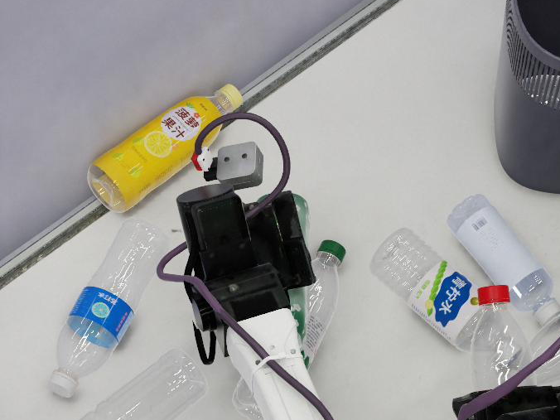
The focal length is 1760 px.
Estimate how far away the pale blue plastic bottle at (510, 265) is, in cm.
204.7
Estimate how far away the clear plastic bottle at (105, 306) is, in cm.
201.9
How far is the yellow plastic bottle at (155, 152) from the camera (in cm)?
213.9
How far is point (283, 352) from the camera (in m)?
1.59
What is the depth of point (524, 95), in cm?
196.4
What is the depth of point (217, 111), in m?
2.10
